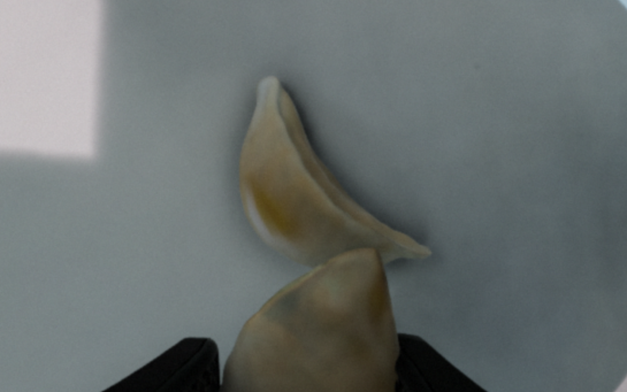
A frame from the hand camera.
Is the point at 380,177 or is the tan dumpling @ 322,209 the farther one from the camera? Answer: The point at 380,177
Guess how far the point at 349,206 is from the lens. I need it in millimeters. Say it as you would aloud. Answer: One hundred thirty-one millimetres
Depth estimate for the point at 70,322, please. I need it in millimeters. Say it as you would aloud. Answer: One hundred forty-two millimetres
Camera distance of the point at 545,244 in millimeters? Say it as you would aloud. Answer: One hundred fifty-eight millimetres
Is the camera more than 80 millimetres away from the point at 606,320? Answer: Yes
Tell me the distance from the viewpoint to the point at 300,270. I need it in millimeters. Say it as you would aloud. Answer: One hundred forty-nine millimetres
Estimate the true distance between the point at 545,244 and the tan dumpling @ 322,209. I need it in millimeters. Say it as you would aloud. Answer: Seventy-seven millimetres
